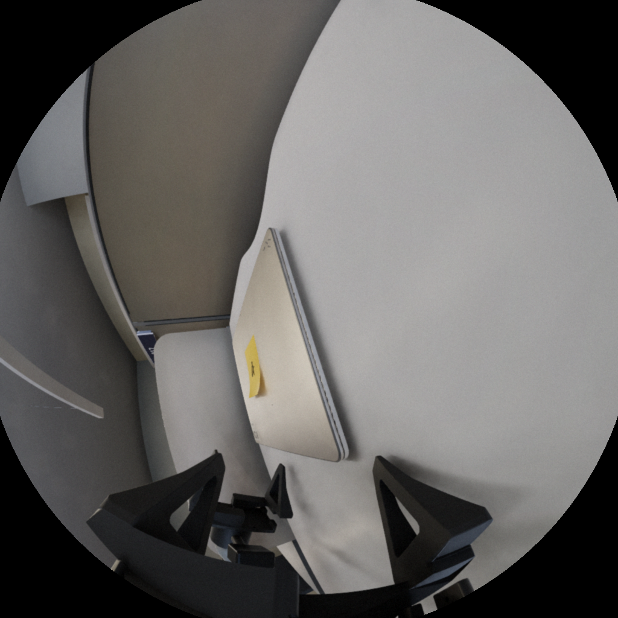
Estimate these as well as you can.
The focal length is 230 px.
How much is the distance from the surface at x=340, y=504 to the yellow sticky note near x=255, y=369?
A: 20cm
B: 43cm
A
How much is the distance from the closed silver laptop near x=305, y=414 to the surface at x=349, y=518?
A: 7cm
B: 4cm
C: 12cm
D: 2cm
C
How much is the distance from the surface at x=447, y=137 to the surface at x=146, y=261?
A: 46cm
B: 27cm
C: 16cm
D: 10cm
A
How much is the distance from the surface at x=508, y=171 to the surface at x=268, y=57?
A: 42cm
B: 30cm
B
